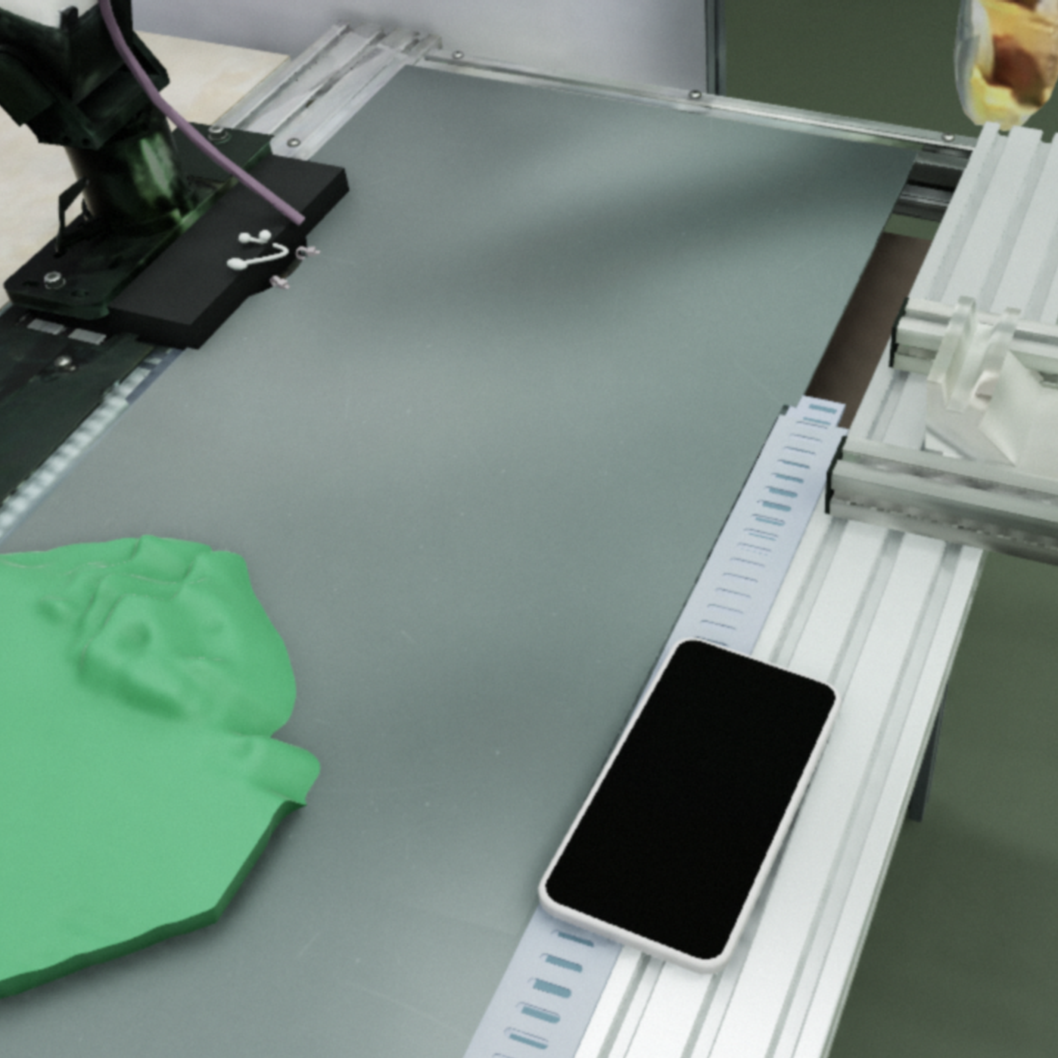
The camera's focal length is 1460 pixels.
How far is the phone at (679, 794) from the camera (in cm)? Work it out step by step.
True span ≈ 8.2 cm
Edge pixels: (607, 762), (782, 840)
Span in the image = √((782 - 607)² + (840 - 762)²) = 192 px
Depth = focal length × true span / span in the image = 1460 × 8.2 / 192 = 62.4 cm
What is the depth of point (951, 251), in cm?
93.3
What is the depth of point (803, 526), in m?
0.75
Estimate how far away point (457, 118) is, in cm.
103.4
